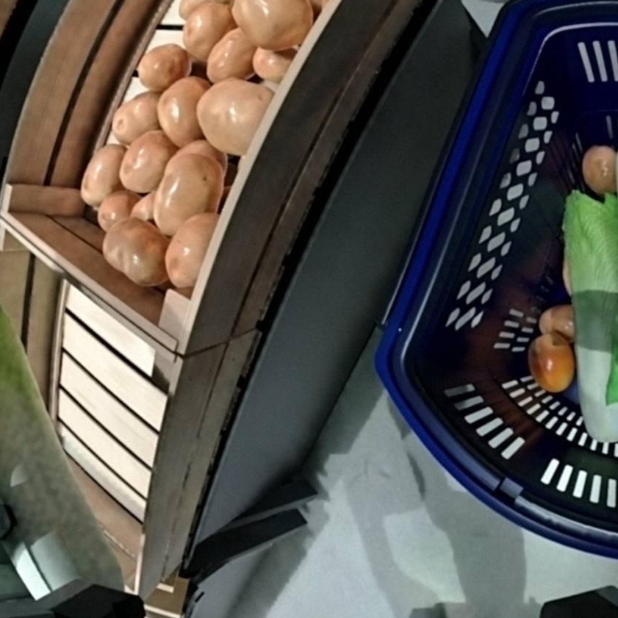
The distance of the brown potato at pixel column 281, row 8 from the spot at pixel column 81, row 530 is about 39 cm.
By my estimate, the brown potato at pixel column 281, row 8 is 26 cm from the camera.
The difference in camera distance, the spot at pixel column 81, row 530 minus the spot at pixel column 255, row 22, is -8 cm.
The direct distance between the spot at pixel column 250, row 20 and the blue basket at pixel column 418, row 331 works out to 30 cm.
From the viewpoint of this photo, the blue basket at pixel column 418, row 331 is 32 cm away.
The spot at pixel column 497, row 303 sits 39 cm from the camera.
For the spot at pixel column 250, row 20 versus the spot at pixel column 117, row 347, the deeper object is the spot at pixel column 117, row 347.
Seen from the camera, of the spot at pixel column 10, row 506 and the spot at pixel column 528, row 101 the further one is the spot at pixel column 528, row 101.
